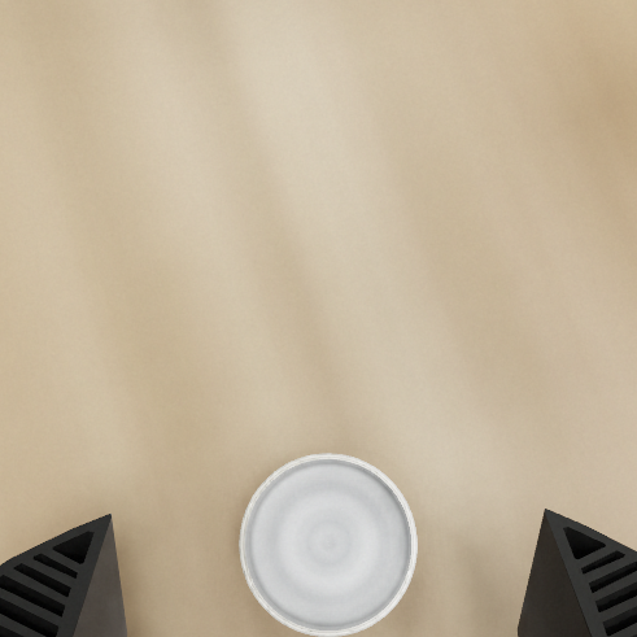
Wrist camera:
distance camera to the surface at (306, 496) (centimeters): 17.1
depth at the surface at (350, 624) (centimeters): 16.3
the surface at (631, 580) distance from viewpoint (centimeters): 10.2
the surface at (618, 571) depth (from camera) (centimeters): 10.4
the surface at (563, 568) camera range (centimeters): 10.4
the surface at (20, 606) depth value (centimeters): 10.0
